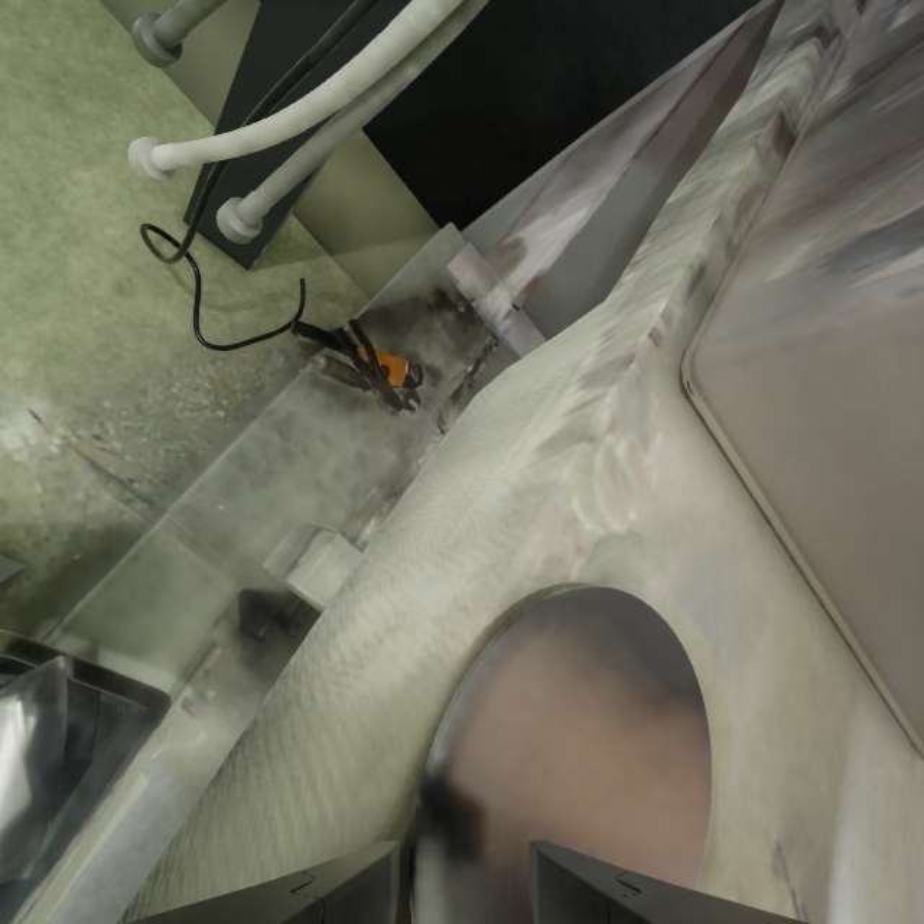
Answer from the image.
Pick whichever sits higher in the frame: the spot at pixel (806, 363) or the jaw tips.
the spot at pixel (806, 363)
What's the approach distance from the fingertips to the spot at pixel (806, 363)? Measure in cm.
4.0 centimeters
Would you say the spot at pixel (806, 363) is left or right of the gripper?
right
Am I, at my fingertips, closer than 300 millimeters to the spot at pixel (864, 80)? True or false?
false
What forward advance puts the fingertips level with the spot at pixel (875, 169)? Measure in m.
0.063 meters
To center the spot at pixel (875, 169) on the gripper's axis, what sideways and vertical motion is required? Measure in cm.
16.0 centimeters to the right, then 21.1 centimeters up
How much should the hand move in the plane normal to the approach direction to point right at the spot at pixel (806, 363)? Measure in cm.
11.1 centimeters to the right, then 12.6 centimeters up
